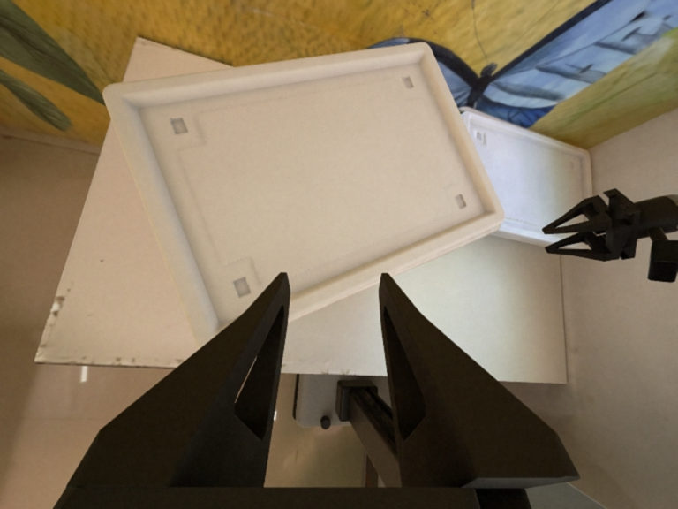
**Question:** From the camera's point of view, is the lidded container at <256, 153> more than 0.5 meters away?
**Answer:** no

